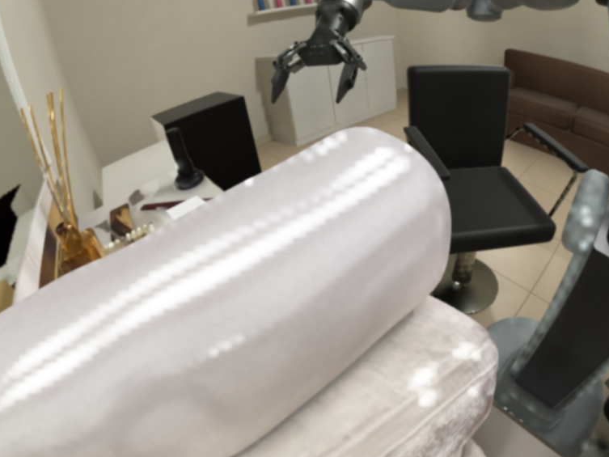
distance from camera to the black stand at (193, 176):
626 millimetres
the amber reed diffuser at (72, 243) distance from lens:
271 millimetres
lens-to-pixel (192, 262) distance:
80 millimetres
